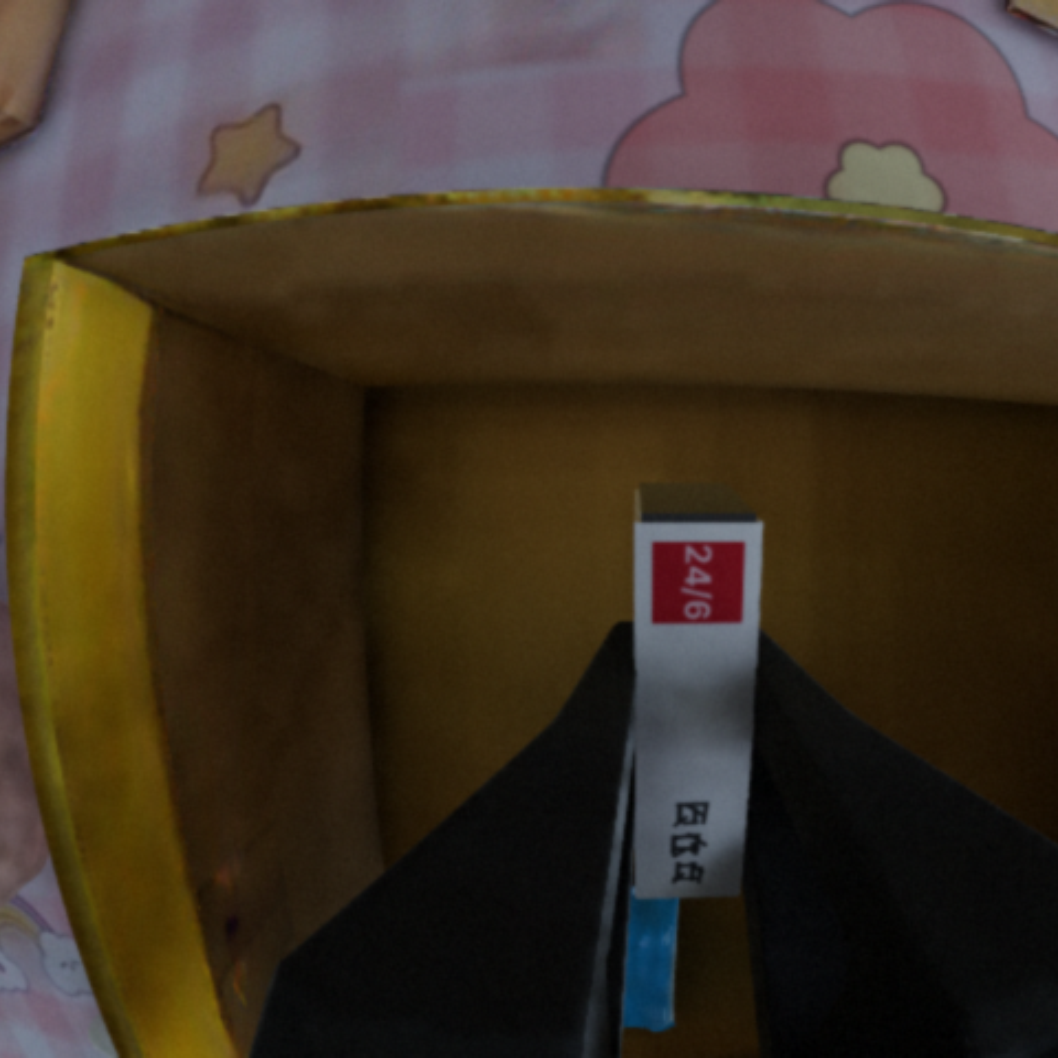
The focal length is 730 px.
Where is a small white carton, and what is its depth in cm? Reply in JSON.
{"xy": [710, 671], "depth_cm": 8.5}
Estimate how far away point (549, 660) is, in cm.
17.8
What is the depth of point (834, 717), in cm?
7.0
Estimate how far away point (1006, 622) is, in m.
0.179
